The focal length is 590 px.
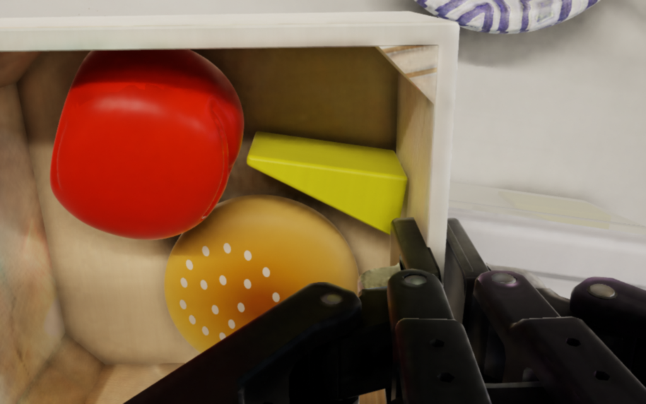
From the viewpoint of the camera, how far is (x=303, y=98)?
0.630 feet

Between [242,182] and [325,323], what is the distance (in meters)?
0.099

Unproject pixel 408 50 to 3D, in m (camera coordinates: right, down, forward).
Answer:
(0.019, -0.033, 0.130)

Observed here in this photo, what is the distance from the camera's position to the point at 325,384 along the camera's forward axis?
0.121 meters

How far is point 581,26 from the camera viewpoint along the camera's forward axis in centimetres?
33.4

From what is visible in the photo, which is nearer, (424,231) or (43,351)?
(424,231)

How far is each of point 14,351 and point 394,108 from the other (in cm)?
14.3

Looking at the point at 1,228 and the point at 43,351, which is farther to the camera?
the point at 43,351

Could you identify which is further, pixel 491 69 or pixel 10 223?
pixel 491 69

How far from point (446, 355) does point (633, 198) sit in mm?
337

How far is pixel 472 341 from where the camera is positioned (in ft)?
0.439

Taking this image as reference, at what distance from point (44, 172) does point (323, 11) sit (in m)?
0.184

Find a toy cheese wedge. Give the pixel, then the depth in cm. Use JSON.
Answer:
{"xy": [287, 158], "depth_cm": 17.0}

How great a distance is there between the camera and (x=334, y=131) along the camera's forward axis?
7.72 inches

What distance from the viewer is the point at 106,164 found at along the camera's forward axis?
5.80 inches

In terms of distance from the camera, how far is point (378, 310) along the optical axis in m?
0.125

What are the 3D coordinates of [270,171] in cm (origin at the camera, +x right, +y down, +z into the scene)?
(-1.5, -0.9, 16.9)

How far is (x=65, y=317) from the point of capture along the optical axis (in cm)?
21.9
